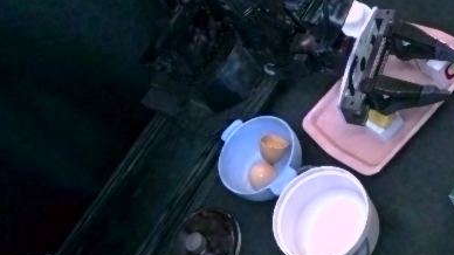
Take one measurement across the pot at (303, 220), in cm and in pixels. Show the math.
Physical size ≈ 12.2 cm
Edge pixels: (279, 197), (376, 242)
Size in pixels = √((376 - 279)² + (242 - 197)²) = 107 px
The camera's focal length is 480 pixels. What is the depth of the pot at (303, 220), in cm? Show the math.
Depth = focal length · physical size / size in pixels = 480 · 12.2 / 107 = 54.7 cm
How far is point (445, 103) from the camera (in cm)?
60.3
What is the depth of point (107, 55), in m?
0.862
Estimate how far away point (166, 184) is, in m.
0.795
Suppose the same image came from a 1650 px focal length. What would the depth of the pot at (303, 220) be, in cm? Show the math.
Depth = focal length · physical size / size in pixels = 1650 · 12.2 / 107 = 188.1 cm
